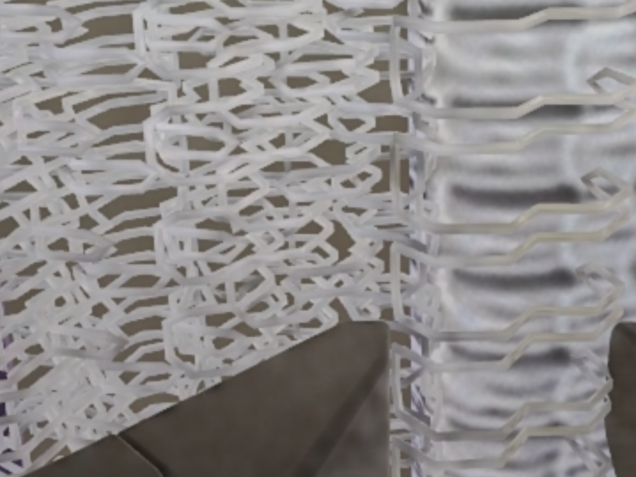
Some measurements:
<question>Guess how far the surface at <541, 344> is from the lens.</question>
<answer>9.5 centimeters</answer>
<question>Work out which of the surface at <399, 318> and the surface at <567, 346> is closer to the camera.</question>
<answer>the surface at <399, 318></answer>
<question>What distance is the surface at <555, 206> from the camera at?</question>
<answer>7.1 centimeters</answer>
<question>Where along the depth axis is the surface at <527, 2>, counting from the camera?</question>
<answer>8.2 centimeters</answer>
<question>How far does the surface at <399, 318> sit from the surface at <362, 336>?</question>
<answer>0.3 centimeters</answer>
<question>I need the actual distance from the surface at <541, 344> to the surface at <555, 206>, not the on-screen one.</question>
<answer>2.7 centimeters</answer>
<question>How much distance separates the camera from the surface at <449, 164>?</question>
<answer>9.2 centimeters</answer>
